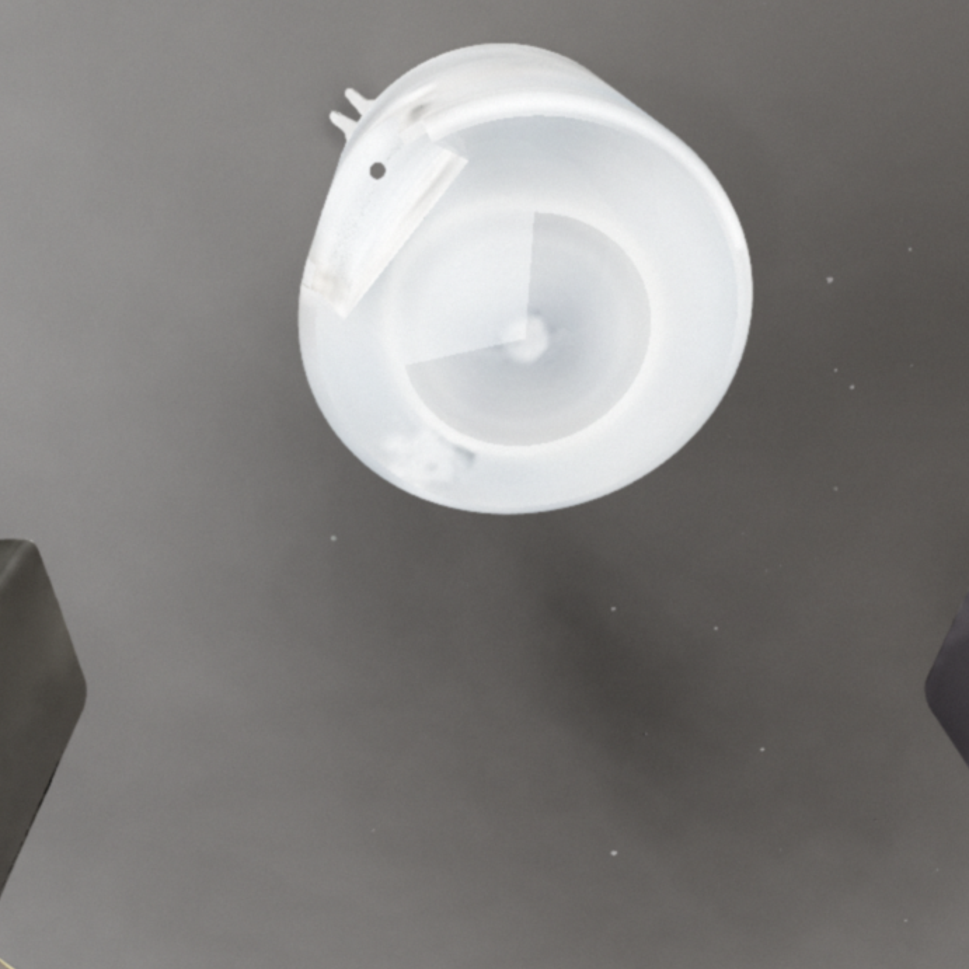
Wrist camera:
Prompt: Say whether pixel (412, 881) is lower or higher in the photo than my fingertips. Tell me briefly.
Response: In the photo, pixel (412, 881) appears lower than the fingertips.

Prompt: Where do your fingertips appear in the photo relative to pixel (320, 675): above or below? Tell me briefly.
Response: In the photo, the fingertips are above pixel (320, 675).

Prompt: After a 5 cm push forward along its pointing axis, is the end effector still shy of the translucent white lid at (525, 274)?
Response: Nope

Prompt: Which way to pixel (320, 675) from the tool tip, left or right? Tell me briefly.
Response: Left, as far as I can tell.

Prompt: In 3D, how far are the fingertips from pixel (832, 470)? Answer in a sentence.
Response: It measures 11.8 cm.

